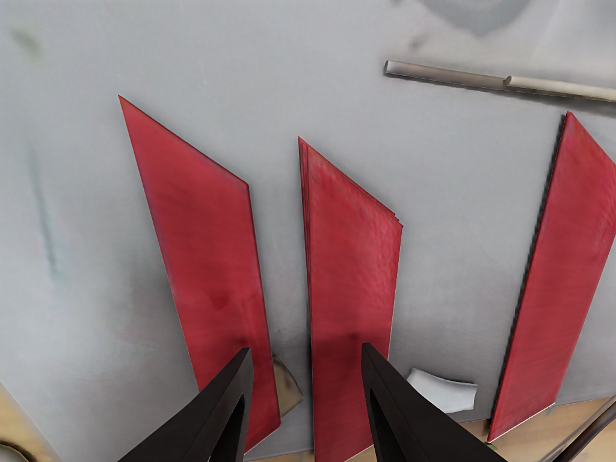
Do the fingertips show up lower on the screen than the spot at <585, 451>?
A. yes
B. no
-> B
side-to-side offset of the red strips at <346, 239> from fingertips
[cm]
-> right 1.4 cm
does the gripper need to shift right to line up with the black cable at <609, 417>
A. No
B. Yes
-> B
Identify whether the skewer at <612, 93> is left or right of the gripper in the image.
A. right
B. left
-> A
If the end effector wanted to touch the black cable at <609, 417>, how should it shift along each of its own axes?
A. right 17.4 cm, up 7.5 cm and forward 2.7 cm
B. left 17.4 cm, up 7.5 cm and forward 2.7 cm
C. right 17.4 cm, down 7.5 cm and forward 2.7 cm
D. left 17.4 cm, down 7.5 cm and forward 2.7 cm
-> C
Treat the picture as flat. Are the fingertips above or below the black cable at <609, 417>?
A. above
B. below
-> A
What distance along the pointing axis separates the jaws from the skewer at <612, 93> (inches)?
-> 0.4 in
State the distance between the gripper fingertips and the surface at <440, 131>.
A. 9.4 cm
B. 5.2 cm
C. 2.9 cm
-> A
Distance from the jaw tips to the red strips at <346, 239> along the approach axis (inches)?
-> 0.3 in
